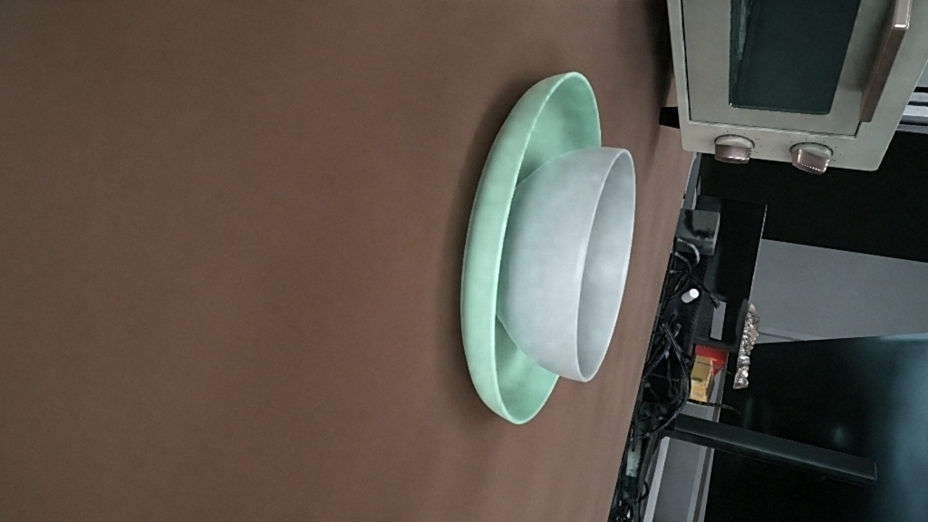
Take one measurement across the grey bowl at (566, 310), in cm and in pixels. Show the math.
Real size: about 10.6 cm
Edge pixels: (546, 369), (583, 148)
Apparent size = sqrt((583 - 546)^2 + (369 - 148)^2) = 224 px
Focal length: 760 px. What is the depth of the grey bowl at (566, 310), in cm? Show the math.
Depth = focal length * real size / apparent size = 760 * 10.6 / 224 = 36.0 cm
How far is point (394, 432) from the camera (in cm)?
29.9
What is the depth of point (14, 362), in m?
0.138
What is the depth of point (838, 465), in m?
1.086
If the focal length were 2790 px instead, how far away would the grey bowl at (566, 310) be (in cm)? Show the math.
Depth = focal length * real size / apparent size = 2790 * 10.6 / 224 = 132.0 cm
